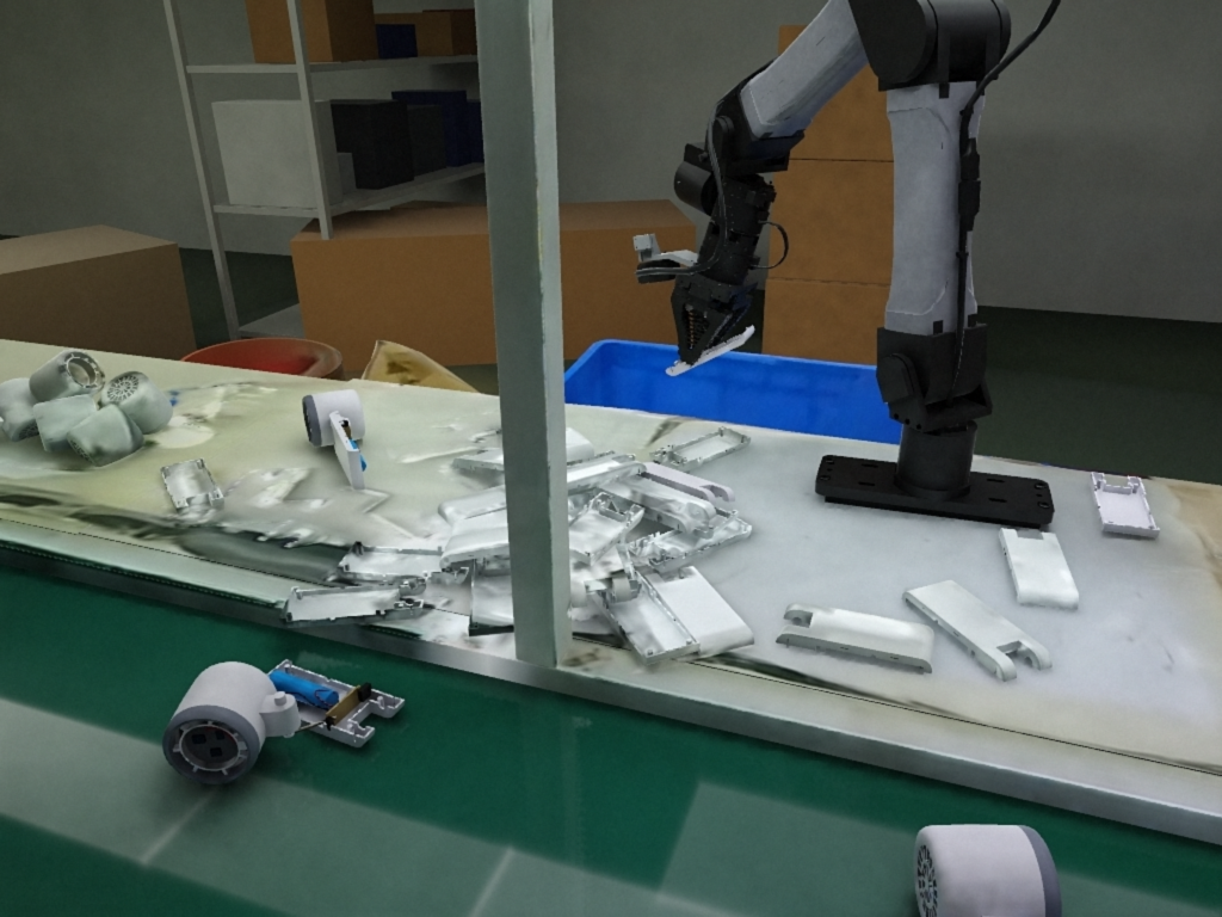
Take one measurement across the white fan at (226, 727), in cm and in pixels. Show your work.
Physical size: about 5.7 cm
Edges: (186, 695), (258, 753)
Size in pixels = sqrt((258 - 186)^2 + (753 - 695)^2) = 92 px
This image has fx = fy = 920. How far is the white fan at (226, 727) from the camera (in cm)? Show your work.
Depth = focal length * physical size / size in pixels = 920 * 5.7 / 92 = 57.0 cm
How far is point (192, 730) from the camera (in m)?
0.546
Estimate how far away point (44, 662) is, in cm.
67.2
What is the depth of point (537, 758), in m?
0.574
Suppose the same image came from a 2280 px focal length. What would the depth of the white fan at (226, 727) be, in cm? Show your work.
Depth = focal length * physical size / size in pixels = 2280 * 5.7 / 92 = 141.3 cm
